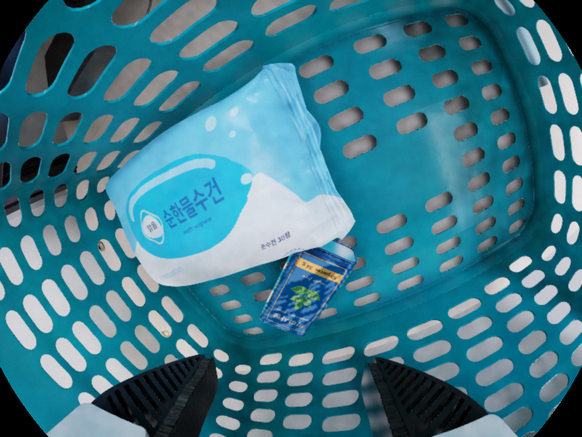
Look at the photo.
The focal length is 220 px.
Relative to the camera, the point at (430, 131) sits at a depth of 11.2 cm.
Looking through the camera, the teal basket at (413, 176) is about 12.4 cm away.
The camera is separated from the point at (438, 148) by 11.5 cm.
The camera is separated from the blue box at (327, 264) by 13.0 cm.
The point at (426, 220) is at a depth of 13.3 cm.
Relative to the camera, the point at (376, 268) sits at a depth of 15.1 cm.
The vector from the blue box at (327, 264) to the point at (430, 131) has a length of 10.4 cm.
